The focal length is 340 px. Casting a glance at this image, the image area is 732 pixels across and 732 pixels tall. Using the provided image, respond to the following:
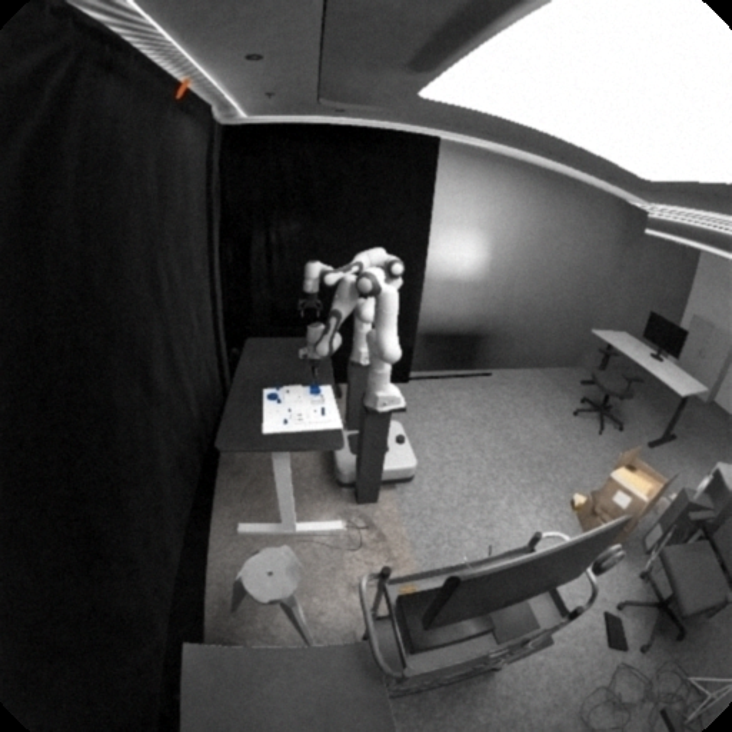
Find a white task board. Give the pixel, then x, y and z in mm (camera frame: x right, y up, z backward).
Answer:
[306,415], at (-296, -246, -1680)

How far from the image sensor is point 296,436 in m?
1.540

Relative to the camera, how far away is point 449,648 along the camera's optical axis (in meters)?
0.776

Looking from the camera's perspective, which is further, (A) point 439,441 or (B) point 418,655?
(A) point 439,441

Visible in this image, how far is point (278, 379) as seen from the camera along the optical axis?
77.27 inches

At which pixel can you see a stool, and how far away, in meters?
[288,571], 1.233 meters

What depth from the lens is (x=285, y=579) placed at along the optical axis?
3.929 ft

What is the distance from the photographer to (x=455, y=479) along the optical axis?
2.376 metres

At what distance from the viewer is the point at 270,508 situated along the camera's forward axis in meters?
2.023

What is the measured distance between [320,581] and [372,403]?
1031mm

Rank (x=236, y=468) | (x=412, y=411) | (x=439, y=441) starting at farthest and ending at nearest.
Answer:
(x=412, y=411)
(x=439, y=441)
(x=236, y=468)

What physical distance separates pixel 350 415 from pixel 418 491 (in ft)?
2.347

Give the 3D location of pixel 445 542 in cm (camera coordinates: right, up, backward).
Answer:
(49.0, -109.1, -188.6)

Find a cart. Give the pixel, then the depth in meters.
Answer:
(552,614), 0.842 meters

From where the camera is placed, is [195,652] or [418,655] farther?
[418,655]

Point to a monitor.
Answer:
[456,594]

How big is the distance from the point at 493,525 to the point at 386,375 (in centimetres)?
129.8

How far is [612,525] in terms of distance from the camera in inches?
26.31

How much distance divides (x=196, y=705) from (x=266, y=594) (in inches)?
25.26

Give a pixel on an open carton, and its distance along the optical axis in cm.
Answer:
(626, 472), 161.9 cm

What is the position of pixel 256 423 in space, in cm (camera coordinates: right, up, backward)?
(-53.1, -28.1, -159.0)

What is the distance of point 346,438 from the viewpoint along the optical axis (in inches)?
93.64
